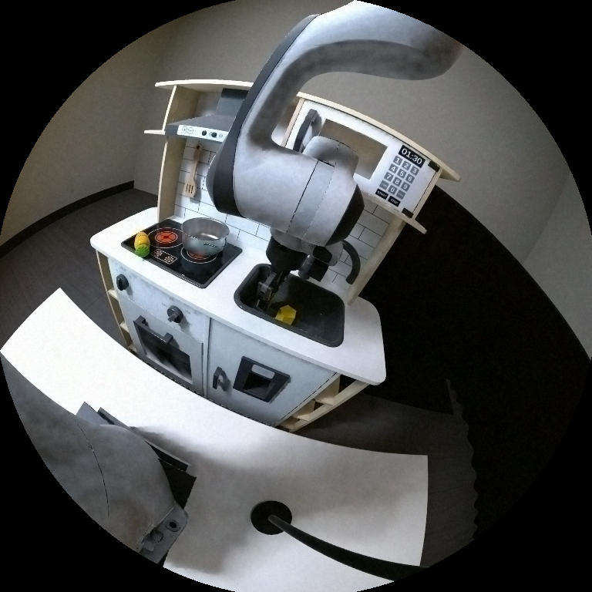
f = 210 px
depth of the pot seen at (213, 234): 20.2 inches
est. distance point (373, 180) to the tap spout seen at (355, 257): 6.9 inches
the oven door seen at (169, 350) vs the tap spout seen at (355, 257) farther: the oven door
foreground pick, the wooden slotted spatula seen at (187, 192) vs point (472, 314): the wooden slotted spatula seen at (187, 192)
